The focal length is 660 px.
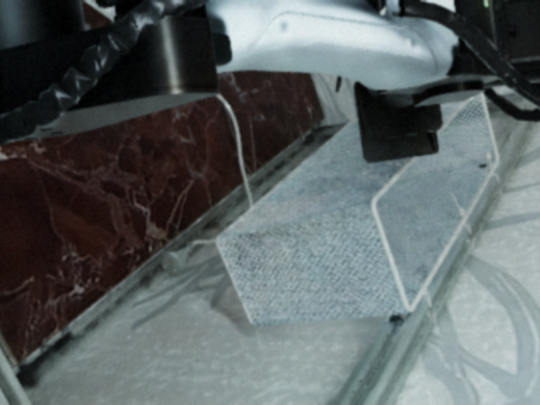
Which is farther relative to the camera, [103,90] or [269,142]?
[269,142]

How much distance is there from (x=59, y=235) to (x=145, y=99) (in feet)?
1.761

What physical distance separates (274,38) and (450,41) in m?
0.132

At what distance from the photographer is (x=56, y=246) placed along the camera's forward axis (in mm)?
718

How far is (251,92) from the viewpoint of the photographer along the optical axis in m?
1.021

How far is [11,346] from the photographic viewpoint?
667 millimetres

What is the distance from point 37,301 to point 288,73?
0.591 metres

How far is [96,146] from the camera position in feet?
2.534

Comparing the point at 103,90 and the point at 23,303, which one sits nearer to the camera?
the point at 103,90

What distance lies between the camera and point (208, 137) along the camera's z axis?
0.932m

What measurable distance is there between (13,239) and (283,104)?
1.758 ft

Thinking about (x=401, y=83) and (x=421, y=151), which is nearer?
(x=401, y=83)

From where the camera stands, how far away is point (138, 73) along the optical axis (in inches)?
8.64

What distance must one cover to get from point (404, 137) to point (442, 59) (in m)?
0.236

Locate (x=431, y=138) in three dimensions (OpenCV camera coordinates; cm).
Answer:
(14.3, -5.7, 58.4)

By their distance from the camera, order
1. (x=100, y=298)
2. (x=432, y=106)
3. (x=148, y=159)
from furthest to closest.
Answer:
1. (x=148, y=159)
2. (x=100, y=298)
3. (x=432, y=106)

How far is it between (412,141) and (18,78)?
403 millimetres

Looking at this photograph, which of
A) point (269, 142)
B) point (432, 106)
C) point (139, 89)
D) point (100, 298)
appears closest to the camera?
point (139, 89)

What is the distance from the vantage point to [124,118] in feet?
0.887

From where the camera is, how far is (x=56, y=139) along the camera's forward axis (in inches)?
28.74

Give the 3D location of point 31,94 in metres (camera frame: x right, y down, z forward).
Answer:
(-0.083, -0.038, 0.234)

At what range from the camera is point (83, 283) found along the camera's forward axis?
29.18 inches

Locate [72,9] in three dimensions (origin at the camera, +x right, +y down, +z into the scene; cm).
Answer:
(-7.8, -7.7, 26.6)
